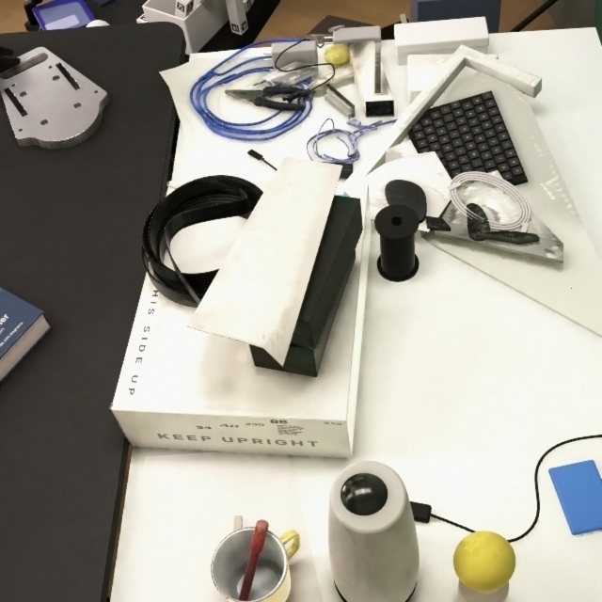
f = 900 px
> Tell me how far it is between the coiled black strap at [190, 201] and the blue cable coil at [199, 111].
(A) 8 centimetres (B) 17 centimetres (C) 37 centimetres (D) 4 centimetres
C
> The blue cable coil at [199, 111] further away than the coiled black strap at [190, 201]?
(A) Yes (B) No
A
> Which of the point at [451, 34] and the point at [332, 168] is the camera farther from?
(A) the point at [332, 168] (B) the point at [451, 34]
B
